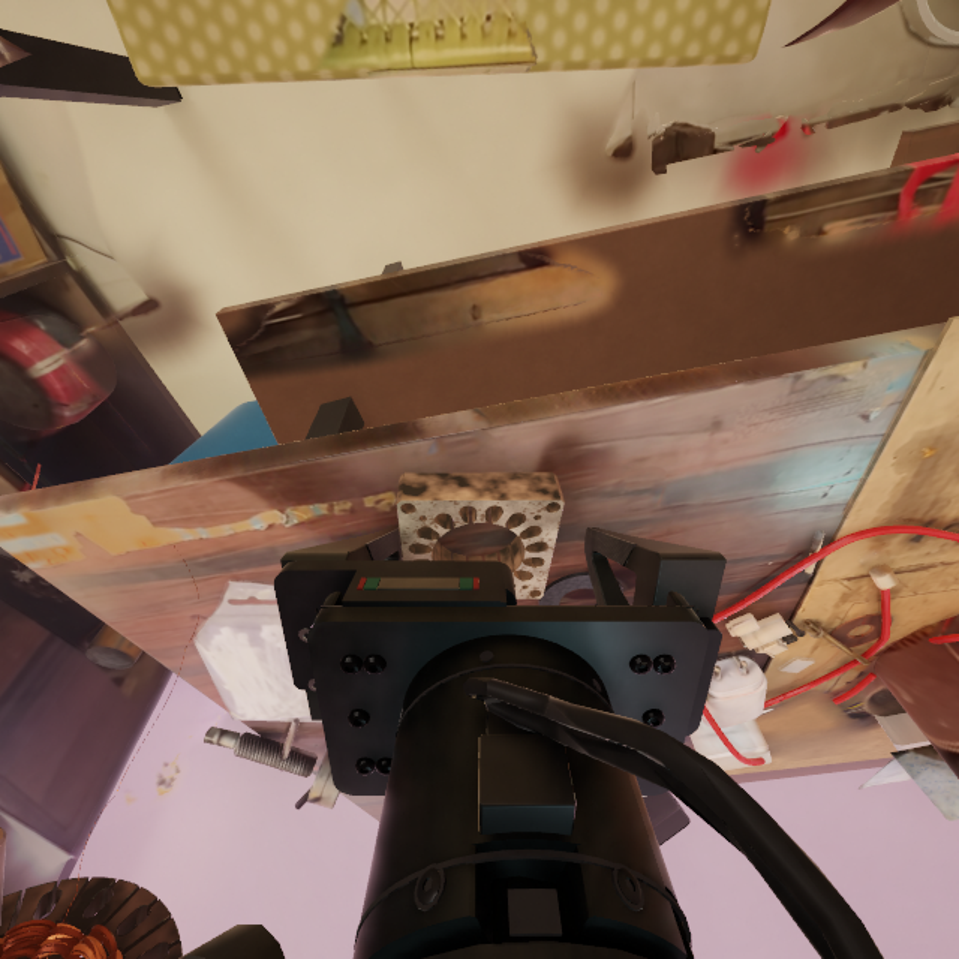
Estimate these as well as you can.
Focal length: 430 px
1. How far forward, along the gripper's axis, is the red cable located at (905, 529) from the tips of the jaws? Measure in cm. Roughly is fine.
about 2 centimeters
2. Determine how far the end effector tips are from the white fitting located at (764, 636). Measure in cm. Roughly is fine.
about 21 centimeters
3. Is the surface at (273, 72) positioned less than 18 centimeters from the arm's fingertips? Yes or no?
no
4. How much left-right adjustment before the fingers are lined up with the red cable located at (905, 529)? Measure in cm. Roughly is fine.
right 22 centimeters
5. Compute the x-y correction (end-effector frame, no approach) needed to point the gripper at the surface at (378, 17). Measure in cm. Roughly is fine.
left 8 centimeters and up 30 centimeters
